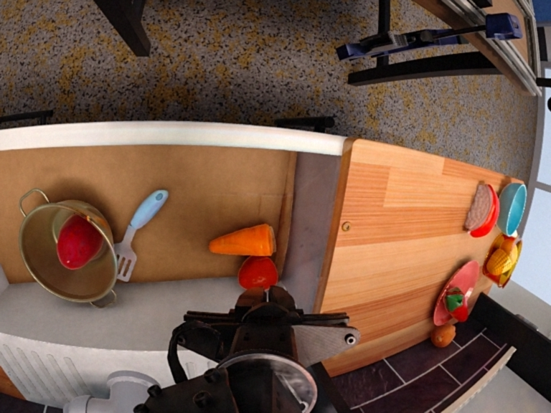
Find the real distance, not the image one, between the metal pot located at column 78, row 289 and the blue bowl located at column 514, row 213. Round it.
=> Close to 0.54 metres.
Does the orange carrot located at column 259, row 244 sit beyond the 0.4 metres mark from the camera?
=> no
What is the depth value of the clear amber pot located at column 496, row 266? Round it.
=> 0.26 metres from the camera.
